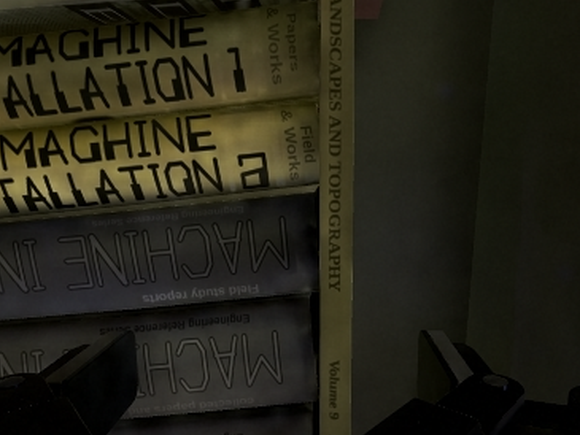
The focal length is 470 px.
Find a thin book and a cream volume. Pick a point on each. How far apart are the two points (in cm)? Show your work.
Thin book: at (334, 367), depth ≈ 12.8 cm
Cream volume: at (204, 167), depth ≈ 15.7 cm
Offset in the image plane ≈ 7.3 cm
Depth offset = 15.7 - 12.8 = 2.9 cm
Total distance = √(offset in the image plane² + depth offset²) = √(7.3² + 2.9²) = 7.9 cm
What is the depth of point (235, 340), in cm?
16.5
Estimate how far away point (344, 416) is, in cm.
13.0
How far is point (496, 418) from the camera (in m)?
0.084
